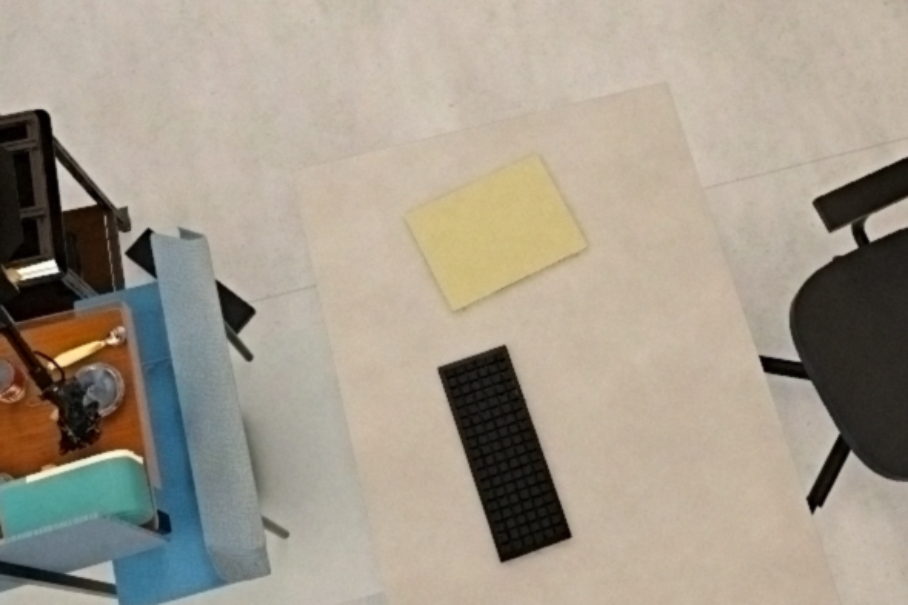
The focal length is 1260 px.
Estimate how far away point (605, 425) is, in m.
2.26
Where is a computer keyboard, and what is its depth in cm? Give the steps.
Pixel: (510, 454)
Edge pixels: (471, 355), (536, 550)
Size in the image = √((536 - 471)² + (550 - 355)²) = 206 px
True size ≈ 36.0 cm
Depth = focal length × true size / size in the image = 1260 × 36.0 / 206 = 220.2 cm
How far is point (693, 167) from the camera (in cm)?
243.3
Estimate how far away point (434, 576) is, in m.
2.16
